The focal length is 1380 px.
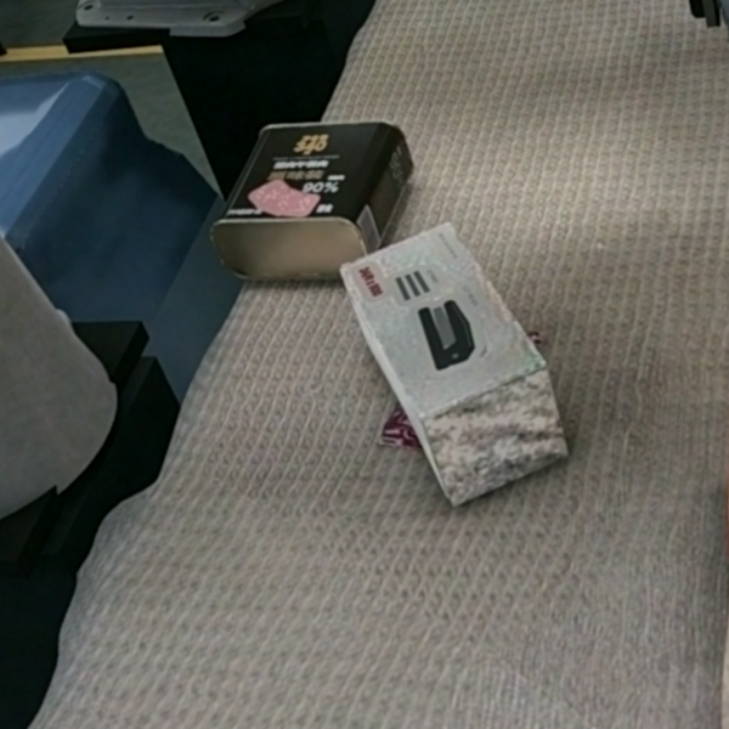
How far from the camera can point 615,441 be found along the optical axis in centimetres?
64.7

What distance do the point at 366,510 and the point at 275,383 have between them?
0.111m

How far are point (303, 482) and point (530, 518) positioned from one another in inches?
4.65

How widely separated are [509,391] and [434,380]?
3.5 centimetres

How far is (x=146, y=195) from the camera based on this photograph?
101.9cm

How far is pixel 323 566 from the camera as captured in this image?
2.105ft

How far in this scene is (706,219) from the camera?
2.459ft

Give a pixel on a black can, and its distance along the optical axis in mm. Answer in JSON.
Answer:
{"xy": [346, 192], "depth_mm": 773}

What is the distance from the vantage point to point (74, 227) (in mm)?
939

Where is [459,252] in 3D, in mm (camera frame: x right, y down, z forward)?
(48, -56, 687)

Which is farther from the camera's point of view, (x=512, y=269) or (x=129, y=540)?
(x=512, y=269)

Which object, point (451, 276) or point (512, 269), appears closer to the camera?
point (451, 276)

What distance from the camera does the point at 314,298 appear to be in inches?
30.91

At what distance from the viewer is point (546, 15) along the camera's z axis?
0.947m

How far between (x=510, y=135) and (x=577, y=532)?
321 mm

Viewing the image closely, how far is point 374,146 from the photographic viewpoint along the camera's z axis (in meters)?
0.799

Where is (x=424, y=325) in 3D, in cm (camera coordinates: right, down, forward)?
(2.9, -1.9, 65.4)

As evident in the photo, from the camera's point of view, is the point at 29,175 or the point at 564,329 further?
the point at 29,175

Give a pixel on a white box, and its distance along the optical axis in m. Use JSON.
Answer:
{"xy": [436, 344], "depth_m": 0.641}
